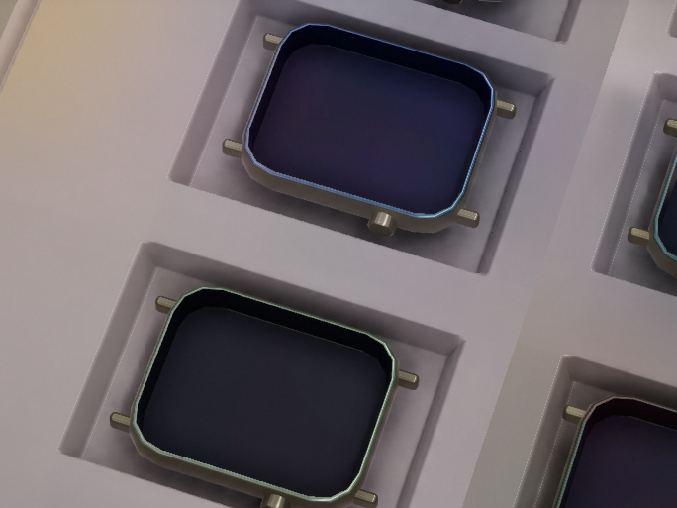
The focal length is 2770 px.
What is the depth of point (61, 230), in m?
0.549
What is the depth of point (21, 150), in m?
0.557
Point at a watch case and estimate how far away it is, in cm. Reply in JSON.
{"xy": [342, 91], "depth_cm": 56.7}
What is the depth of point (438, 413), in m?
0.533
